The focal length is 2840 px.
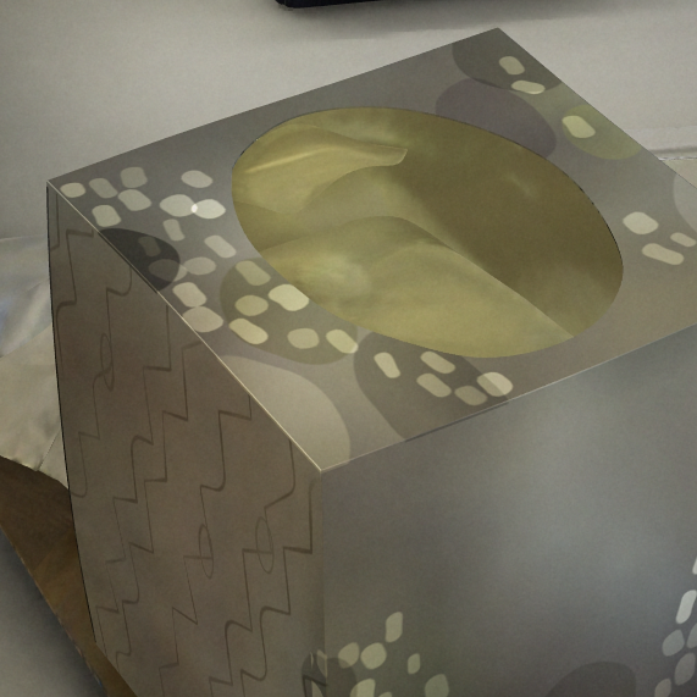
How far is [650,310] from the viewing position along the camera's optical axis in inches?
21.46

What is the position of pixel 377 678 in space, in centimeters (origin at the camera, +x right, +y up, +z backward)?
(0.6, -6.4, -54.7)

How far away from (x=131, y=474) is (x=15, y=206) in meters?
0.303

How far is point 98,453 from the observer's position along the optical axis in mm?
603

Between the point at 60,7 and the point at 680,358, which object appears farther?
the point at 60,7

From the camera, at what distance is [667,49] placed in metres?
0.934

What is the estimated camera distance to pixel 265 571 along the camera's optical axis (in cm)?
54.6

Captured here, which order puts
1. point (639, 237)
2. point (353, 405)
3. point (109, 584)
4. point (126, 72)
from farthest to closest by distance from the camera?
1. point (126, 72)
2. point (109, 584)
3. point (639, 237)
4. point (353, 405)

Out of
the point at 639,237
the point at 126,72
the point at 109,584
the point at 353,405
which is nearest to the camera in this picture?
the point at 353,405

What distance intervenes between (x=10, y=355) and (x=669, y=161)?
0.814ft

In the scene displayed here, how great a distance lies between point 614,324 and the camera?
21.33 inches

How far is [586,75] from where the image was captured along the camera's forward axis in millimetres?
924

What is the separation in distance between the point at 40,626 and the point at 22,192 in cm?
19.0

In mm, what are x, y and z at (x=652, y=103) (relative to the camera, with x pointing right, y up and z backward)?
(98, 79, -911)

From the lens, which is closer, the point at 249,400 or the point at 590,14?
the point at 249,400

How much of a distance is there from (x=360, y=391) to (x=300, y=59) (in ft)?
1.394

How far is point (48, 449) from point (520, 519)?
7.25 inches

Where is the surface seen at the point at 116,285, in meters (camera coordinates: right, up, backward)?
(-0.046, 0.013, -0.565)

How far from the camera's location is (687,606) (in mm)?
589

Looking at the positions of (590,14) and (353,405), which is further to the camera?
(590,14)

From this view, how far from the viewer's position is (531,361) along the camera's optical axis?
1.748ft

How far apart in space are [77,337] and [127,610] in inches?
2.72

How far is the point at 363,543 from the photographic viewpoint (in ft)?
1.720
